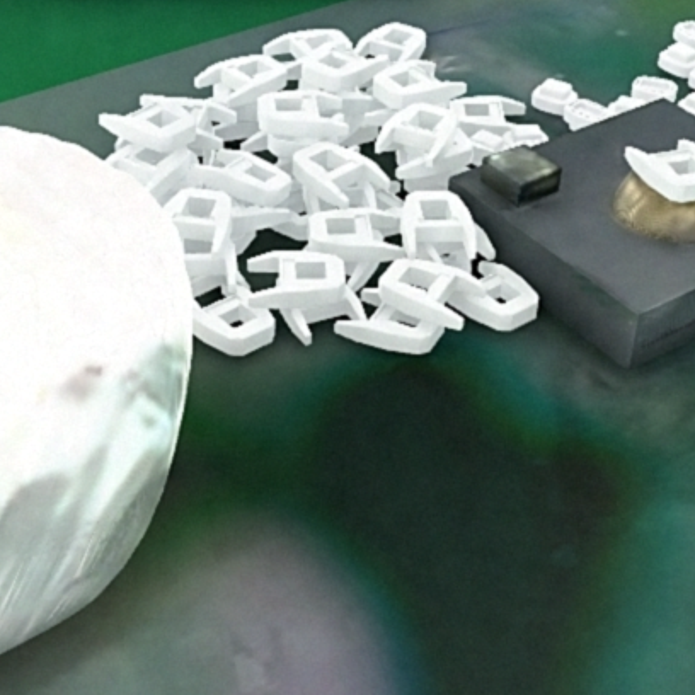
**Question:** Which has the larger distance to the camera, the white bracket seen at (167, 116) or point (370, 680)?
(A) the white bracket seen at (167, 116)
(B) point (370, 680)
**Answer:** A

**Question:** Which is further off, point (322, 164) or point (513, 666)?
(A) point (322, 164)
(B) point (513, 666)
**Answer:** A

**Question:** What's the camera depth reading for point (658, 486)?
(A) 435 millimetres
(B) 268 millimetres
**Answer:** A

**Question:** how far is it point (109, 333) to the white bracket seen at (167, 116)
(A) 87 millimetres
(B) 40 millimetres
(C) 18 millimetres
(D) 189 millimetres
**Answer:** D

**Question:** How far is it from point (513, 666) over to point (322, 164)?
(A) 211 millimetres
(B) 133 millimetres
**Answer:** A

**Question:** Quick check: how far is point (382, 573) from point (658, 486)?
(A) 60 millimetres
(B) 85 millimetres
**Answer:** B

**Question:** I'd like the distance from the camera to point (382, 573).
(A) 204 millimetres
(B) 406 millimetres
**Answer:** B

